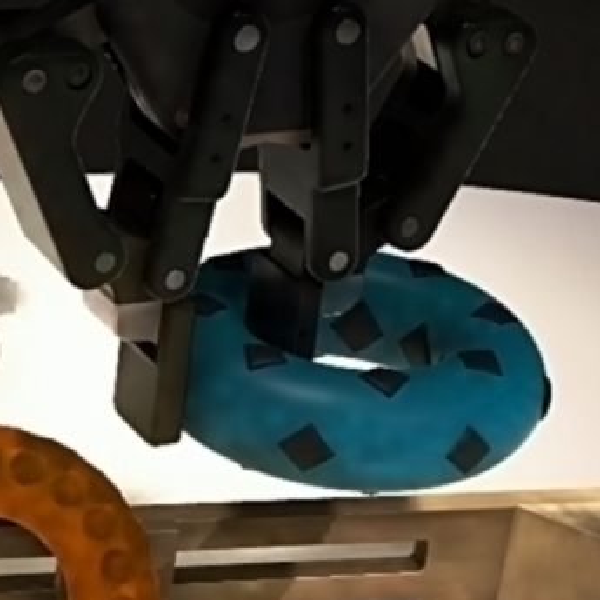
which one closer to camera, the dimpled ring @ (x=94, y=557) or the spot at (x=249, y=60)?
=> The spot at (x=249, y=60).
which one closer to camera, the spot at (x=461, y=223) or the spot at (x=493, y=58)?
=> The spot at (x=493, y=58).
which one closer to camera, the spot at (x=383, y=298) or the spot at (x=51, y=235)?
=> The spot at (x=51, y=235).
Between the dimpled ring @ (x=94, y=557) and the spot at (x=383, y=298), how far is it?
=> 9.7 centimetres.
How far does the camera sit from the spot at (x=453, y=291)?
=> 62.7 centimetres.
